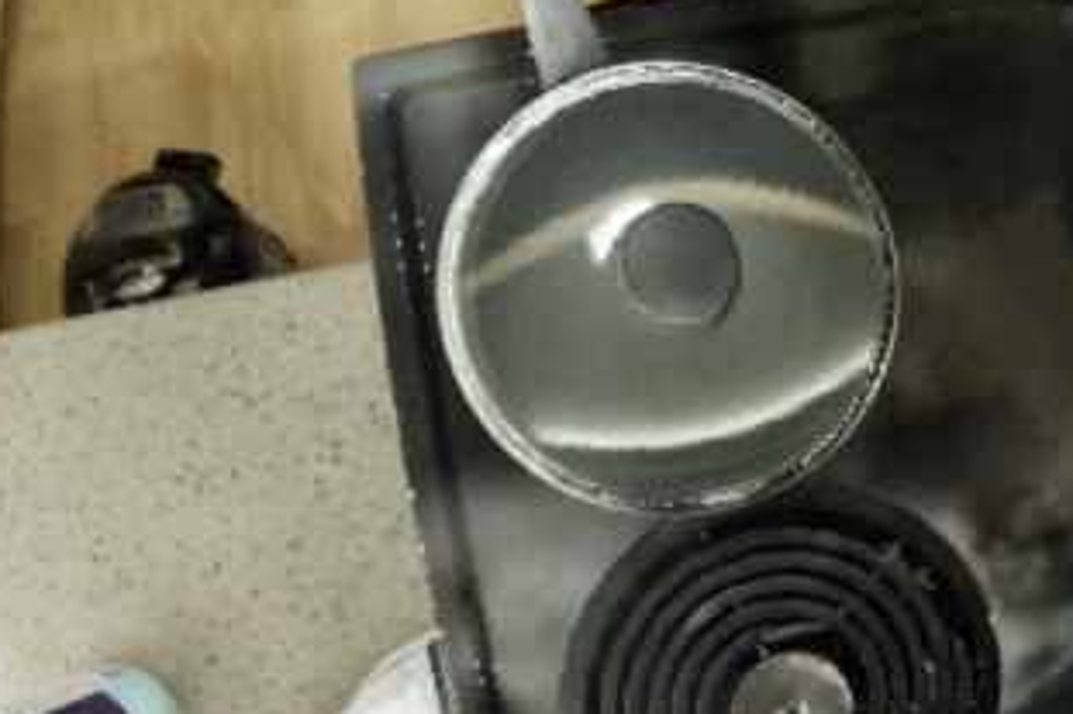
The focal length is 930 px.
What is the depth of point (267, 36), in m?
1.48
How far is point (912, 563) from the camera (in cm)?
45.6
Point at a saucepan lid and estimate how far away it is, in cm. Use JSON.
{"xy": [622, 329], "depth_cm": 36.2}
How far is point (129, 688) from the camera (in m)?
0.44
